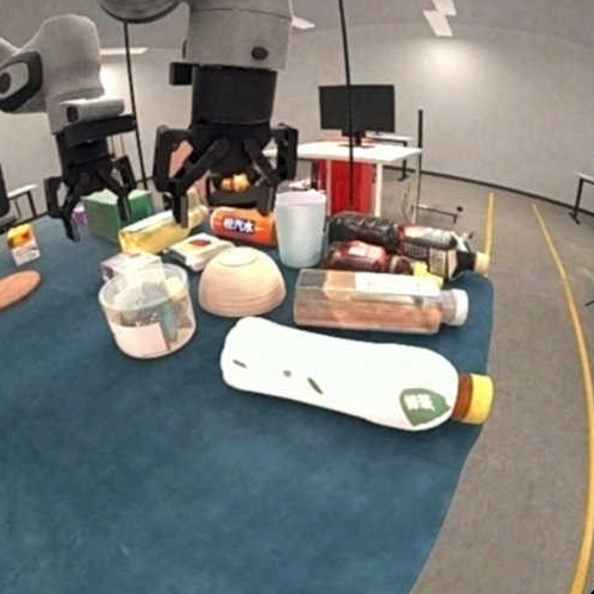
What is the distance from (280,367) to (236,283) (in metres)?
0.156

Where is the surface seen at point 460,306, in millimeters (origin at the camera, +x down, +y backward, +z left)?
(12, -325, -183)

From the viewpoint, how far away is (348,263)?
0.415 m

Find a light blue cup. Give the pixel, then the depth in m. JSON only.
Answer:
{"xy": [300, 219], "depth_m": 0.439}

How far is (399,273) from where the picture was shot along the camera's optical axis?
39.5cm

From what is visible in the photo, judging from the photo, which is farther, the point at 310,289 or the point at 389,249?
the point at 389,249

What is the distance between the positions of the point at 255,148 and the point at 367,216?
0.281 meters

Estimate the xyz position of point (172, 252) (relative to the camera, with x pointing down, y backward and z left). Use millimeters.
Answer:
(-76, -513, 214)

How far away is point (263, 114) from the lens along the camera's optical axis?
0.773ft

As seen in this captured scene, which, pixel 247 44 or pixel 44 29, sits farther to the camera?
pixel 44 29

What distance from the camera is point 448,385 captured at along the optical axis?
21.0cm

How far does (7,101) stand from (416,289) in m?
0.574

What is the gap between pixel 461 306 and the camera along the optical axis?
325mm

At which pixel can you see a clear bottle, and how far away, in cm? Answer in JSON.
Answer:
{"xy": [425, 314], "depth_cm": 31.8}

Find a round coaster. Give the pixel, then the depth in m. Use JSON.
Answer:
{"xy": [2, 293], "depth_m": 0.409}

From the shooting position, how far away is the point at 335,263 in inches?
16.59

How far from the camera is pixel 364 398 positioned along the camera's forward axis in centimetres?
22.1

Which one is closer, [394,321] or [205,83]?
[205,83]

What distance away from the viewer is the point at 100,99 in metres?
0.275

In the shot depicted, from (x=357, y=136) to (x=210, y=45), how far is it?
6.632ft

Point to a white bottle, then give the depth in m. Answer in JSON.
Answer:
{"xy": [414, 374], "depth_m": 0.214}
